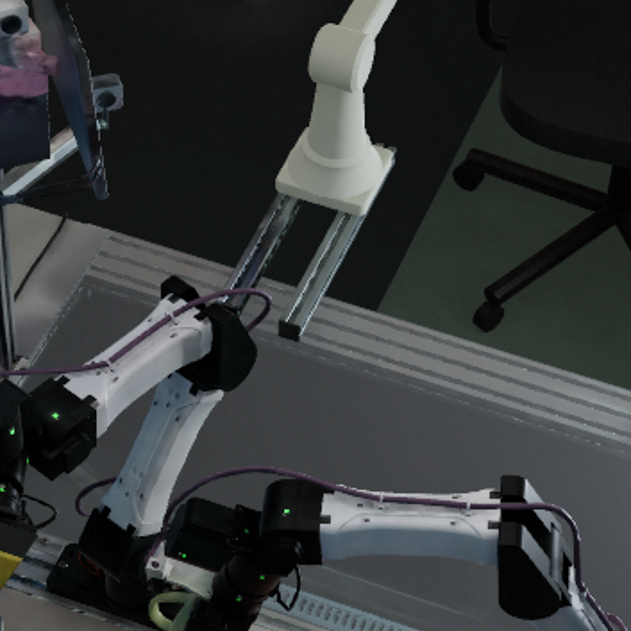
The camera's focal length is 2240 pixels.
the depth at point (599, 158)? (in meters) 3.69 metres
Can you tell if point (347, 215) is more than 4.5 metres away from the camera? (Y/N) N
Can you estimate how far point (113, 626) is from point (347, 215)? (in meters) 0.73 metres
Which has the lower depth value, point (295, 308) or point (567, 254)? point (295, 308)
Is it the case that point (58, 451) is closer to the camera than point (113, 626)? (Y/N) Y
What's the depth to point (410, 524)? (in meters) 2.22 metres
